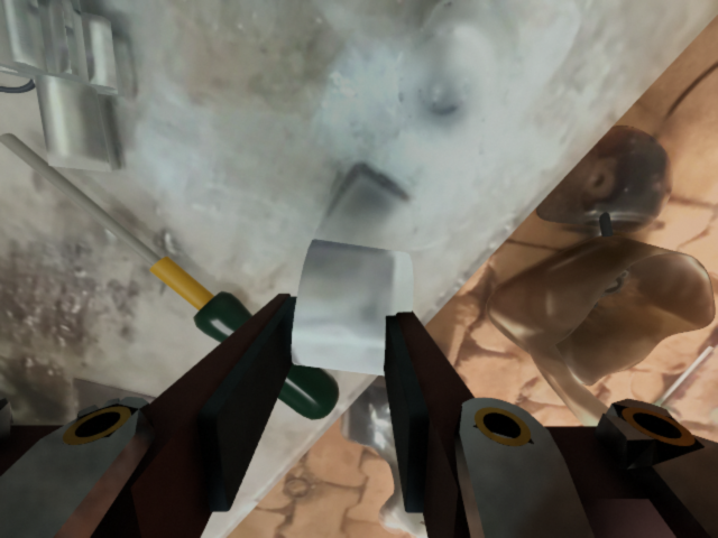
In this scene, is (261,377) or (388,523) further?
(388,523)

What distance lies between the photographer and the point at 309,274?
0.273 feet

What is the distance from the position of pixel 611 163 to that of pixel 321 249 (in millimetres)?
539

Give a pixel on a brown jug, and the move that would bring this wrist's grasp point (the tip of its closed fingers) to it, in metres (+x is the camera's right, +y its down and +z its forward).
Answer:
(546,308), offset (0.296, 0.042, 0.325)

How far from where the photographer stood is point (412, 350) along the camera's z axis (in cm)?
6.0

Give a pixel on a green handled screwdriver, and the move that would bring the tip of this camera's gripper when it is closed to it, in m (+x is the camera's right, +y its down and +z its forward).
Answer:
[229,315], offset (-0.062, 0.005, 0.046)

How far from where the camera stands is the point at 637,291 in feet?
1.647

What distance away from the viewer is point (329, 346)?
8.4 cm

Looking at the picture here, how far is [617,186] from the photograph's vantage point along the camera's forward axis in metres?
0.428

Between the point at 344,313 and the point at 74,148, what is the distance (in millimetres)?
138

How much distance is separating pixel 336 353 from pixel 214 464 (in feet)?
0.144

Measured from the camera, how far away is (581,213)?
456 millimetres

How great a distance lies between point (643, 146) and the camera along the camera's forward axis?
410 millimetres

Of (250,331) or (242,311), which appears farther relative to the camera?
(242,311)

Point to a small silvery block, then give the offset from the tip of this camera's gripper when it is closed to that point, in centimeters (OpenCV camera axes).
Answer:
(348, 336), offset (0.4, 0.1, -1.9)

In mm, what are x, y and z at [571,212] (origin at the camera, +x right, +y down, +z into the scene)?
(351, -94, 459)

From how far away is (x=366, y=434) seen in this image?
1.493ft

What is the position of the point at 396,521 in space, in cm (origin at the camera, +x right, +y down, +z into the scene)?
(4.5, 30.5, 33.4)

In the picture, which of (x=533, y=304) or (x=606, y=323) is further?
(x=606, y=323)

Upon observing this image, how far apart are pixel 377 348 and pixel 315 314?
2.1cm
